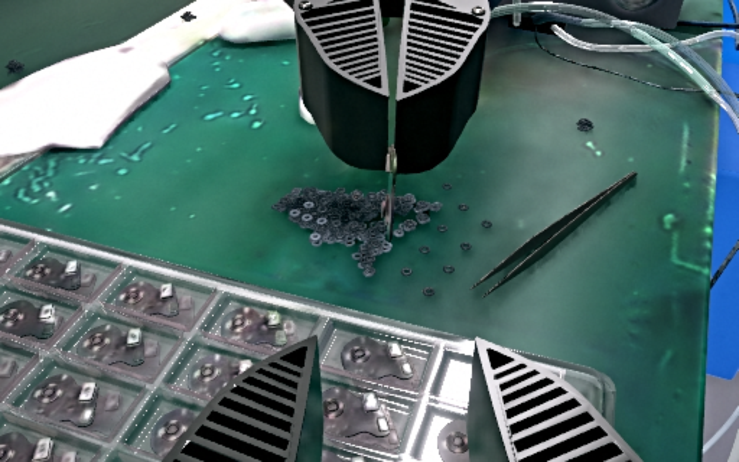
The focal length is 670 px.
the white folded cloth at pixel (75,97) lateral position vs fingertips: left 18.9 centimetres
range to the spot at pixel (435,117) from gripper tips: 6.9 centimetres
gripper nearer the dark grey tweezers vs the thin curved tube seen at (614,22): the dark grey tweezers
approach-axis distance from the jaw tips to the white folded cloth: 30.5 centimetres
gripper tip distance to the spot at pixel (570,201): 25.1 centimetres
